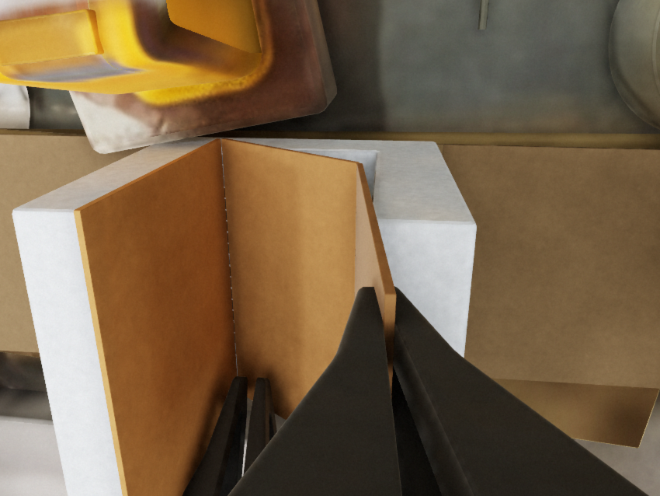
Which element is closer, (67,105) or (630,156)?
(630,156)

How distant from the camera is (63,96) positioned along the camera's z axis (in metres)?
0.301

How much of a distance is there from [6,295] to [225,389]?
0.487ft

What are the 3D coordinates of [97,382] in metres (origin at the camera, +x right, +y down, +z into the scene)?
(-0.071, 0.041, 0.167)

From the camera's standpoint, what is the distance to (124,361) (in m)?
0.162

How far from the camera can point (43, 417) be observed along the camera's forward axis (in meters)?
0.351

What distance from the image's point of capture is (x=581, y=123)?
28.3 centimetres

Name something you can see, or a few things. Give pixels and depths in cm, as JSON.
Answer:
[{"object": "long narrow strip", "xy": [485, 0], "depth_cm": 26.2}]

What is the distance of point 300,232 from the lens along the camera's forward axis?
210 mm

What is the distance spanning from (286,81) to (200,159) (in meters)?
0.053

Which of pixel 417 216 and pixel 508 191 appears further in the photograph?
pixel 508 191

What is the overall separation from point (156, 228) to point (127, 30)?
6.4cm

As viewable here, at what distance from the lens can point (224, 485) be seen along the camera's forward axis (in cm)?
24.8

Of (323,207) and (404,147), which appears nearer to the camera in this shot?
(323,207)

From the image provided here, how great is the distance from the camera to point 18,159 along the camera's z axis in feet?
0.901

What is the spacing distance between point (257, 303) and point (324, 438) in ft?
0.593

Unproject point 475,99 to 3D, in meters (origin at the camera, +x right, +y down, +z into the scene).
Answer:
(0.077, -0.078, 0.283)

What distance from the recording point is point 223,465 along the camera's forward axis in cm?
22.0
